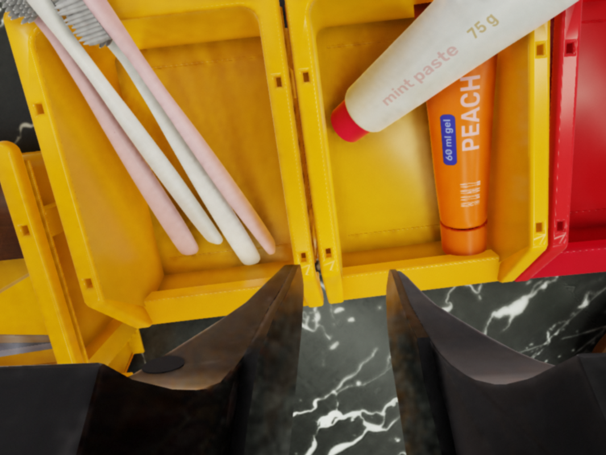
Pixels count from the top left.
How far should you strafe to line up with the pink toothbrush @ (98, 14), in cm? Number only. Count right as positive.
-9.3
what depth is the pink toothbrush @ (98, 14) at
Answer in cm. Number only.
17.1
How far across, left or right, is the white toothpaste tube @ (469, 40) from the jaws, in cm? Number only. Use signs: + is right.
5.5
